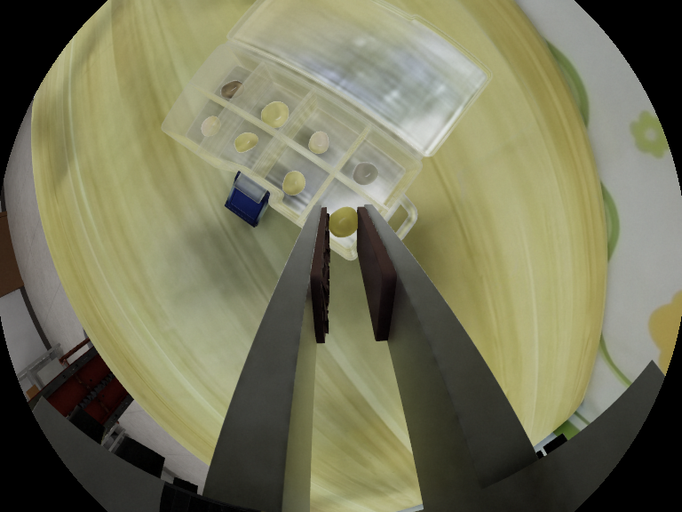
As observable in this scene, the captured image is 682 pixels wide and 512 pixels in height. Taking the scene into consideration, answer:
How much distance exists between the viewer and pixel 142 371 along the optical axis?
168mm

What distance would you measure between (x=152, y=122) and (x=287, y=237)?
0.465ft

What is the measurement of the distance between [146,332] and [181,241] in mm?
103

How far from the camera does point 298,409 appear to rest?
2.5 centimetres

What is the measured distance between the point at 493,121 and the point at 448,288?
0.416 ft

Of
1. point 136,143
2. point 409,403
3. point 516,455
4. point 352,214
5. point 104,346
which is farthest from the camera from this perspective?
point 104,346

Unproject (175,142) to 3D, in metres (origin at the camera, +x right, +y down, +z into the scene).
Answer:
(-0.115, -0.078, 0.124)

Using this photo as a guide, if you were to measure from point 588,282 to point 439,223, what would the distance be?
22.1cm

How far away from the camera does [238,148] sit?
0.12 m

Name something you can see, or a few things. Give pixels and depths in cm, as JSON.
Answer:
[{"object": "pale yellow gemstone", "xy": [290, 183], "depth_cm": 12.6}, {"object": "small yellow gemstone", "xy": [339, 220], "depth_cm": 9.1}, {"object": "small grayish gemstone", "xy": [368, 172], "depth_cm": 12.4}]

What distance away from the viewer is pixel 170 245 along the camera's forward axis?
0.462ft

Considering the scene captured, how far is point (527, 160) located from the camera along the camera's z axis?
0.440 ft

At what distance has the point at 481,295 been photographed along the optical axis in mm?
157

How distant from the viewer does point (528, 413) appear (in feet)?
0.68

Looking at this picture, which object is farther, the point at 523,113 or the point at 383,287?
the point at 523,113

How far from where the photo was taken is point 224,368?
0.17 meters

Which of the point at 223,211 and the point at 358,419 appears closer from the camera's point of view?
the point at 223,211

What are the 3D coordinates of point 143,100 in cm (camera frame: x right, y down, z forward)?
(-15.5, -12.3, 11.2)
